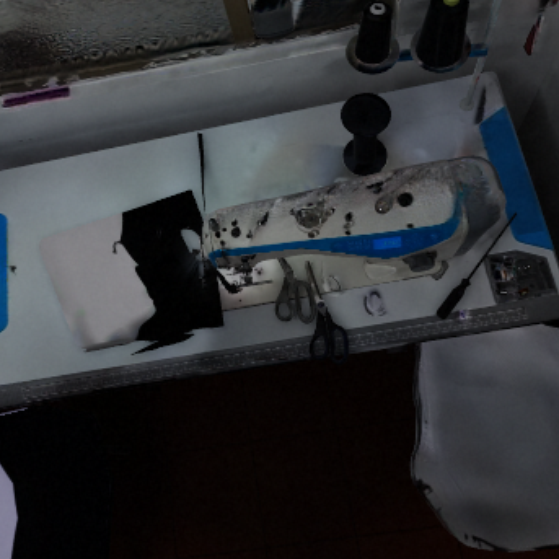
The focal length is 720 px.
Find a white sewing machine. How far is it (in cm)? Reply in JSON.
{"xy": [268, 228], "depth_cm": 129.9}
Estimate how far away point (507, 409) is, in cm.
143.6
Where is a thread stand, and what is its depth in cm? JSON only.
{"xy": [408, 54], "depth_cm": 135.1}
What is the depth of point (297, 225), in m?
1.291
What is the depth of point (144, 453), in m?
2.151
